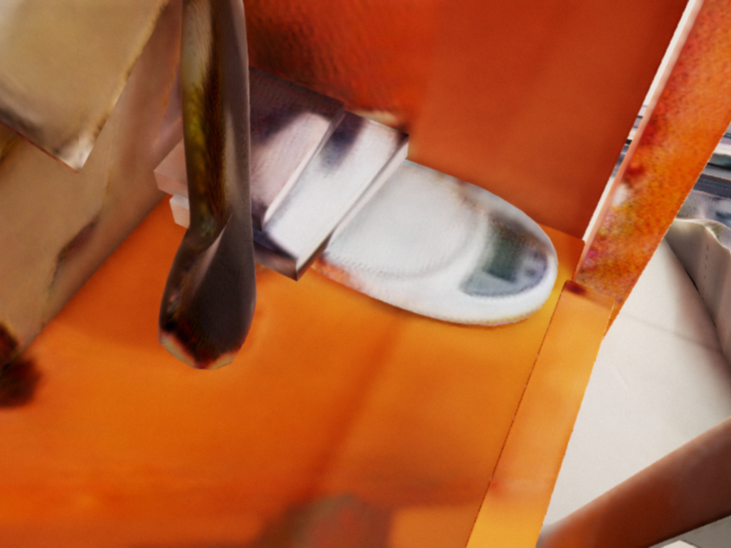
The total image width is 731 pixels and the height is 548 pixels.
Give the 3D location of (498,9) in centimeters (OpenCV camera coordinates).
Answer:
(7.4, -14.6, 42.4)

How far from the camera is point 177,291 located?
1.361ft

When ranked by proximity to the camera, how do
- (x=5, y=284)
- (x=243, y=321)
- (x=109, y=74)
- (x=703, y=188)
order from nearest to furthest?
(x=109, y=74)
(x=5, y=284)
(x=243, y=321)
(x=703, y=188)

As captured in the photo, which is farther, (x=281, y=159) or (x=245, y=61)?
(x=281, y=159)

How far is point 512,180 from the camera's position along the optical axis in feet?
1.702

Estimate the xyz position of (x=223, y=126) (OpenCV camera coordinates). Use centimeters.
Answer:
(-7.8, -8.1, 42.4)

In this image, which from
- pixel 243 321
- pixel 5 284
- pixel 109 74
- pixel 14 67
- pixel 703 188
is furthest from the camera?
pixel 703 188

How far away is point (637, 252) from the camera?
0.460 metres

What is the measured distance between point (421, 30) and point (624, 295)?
0.694 feet

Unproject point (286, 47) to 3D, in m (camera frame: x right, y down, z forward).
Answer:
(-0.053, -0.152, 0.517)

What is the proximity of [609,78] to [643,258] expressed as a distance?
0.111m

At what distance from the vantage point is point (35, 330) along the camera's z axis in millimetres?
468

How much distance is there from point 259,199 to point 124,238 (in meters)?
0.108

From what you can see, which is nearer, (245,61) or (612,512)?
(612,512)

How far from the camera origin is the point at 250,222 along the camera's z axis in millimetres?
460

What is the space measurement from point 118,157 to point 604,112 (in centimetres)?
29.1

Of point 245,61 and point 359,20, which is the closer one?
point 245,61

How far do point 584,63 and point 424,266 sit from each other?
6.13 inches

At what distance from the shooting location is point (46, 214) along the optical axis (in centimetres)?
43.2

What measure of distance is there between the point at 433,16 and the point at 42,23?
21.3cm

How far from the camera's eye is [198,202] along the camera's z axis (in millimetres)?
433

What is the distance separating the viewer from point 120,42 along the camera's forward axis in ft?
1.222

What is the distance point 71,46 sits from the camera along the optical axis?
1.151 ft
